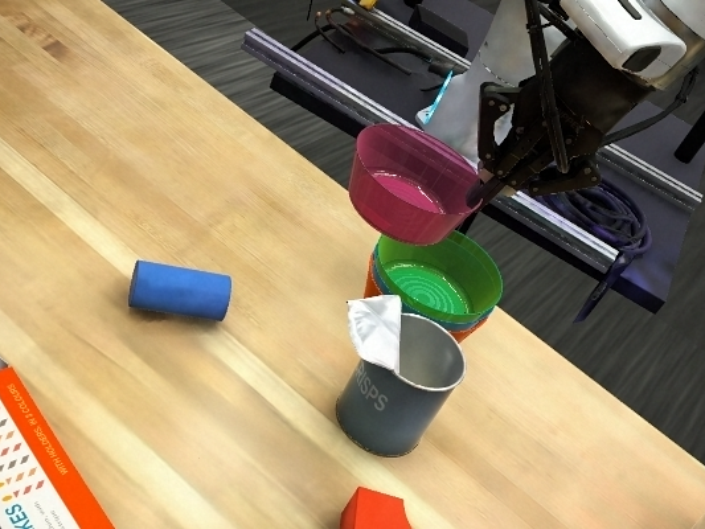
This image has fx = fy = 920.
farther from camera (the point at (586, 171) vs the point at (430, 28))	the point at (430, 28)
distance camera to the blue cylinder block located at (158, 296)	73 cm
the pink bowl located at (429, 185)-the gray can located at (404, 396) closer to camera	the gray can
